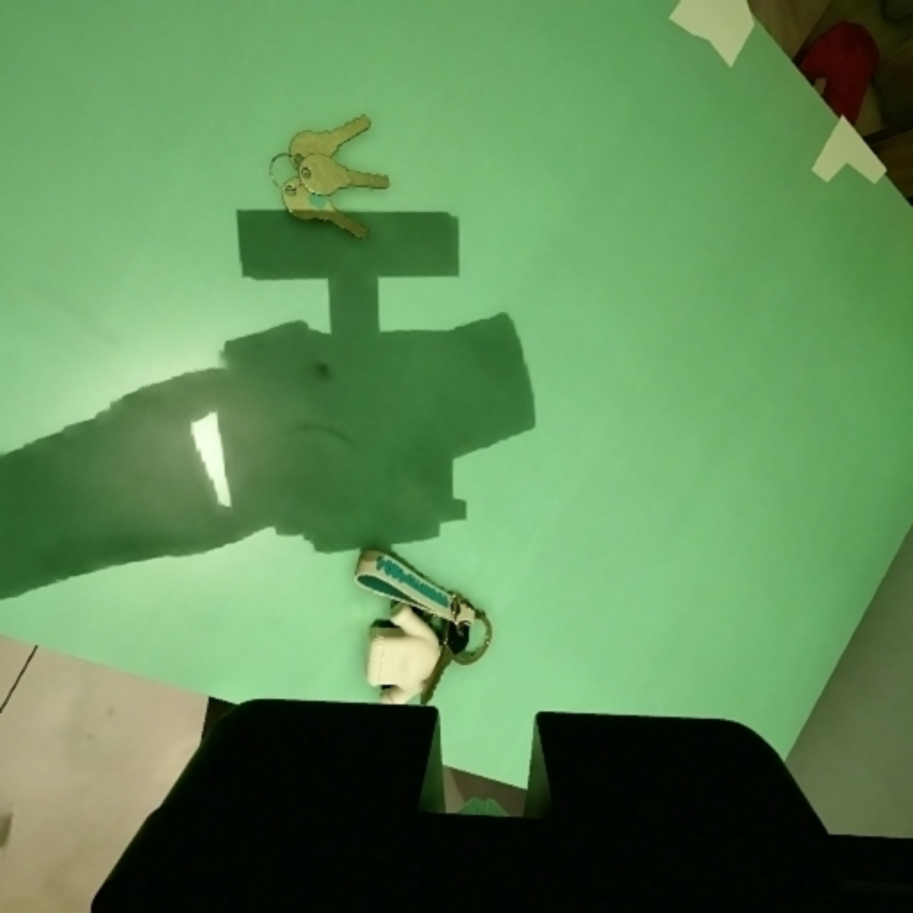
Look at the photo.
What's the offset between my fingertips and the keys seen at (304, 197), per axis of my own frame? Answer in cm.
Left by 9.0 cm, then up by 17.5 cm, then forward by 16.9 cm
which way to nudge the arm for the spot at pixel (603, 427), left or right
Right
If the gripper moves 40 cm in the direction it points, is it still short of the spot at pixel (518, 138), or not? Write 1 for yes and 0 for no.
0
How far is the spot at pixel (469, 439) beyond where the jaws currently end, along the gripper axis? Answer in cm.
19.0 cm
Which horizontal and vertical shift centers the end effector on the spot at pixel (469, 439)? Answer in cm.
Left by 1.0 cm, then up by 5.1 cm
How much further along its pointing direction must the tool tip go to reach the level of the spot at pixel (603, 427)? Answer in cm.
22.4 cm
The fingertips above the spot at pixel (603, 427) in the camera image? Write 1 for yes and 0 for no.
0
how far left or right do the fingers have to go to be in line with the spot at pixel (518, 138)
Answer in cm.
Right by 1.4 cm
